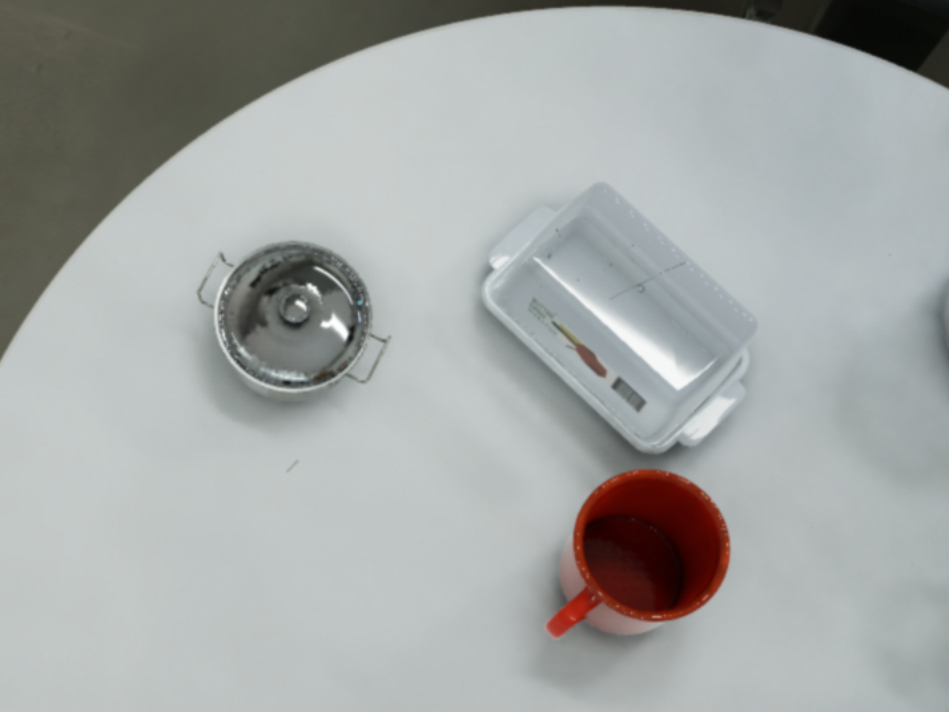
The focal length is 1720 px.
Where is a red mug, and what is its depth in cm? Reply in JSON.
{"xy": [638, 571], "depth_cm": 108.6}
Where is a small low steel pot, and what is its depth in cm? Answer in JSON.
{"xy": [280, 394], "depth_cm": 109.4}
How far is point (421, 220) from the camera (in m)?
1.134
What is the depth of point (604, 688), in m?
1.073
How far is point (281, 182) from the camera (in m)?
1.137
